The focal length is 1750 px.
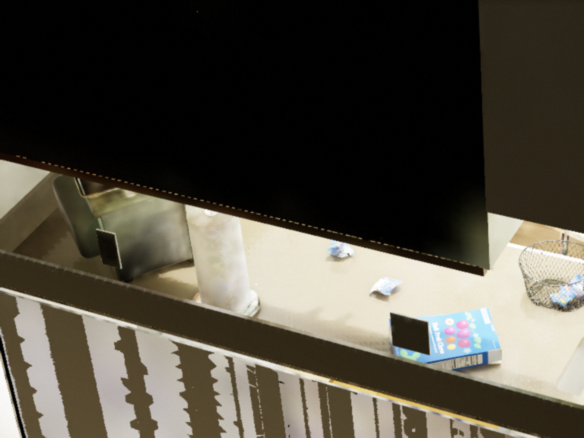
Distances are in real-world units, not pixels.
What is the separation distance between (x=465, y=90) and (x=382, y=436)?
109.8 centimetres

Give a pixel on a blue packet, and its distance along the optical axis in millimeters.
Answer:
(382, 283), 4547 millimeters

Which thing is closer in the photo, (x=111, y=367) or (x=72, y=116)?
(x=72, y=116)

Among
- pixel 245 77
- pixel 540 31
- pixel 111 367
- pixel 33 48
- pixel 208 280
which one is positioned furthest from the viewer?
pixel 111 367

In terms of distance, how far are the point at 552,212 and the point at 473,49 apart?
39.9cm

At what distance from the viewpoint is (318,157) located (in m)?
3.92

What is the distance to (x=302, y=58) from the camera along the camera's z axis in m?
3.77

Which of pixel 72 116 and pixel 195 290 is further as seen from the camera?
pixel 195 290

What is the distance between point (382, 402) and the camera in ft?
14.04

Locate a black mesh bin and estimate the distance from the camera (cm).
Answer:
(541, 284), 448.9 cm

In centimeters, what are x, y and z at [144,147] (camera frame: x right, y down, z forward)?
(-35.0, -16.9, 416.9)

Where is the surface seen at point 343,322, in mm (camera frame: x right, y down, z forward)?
(130, 262, 4454)

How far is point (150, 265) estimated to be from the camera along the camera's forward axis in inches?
183.16

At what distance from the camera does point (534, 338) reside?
4.33m

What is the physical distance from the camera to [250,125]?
12.996 ft

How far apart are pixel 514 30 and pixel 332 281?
1296 mm

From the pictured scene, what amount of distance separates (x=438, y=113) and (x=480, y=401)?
78.1 centimetres

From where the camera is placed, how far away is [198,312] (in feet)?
14.43

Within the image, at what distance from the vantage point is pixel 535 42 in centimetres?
345.3
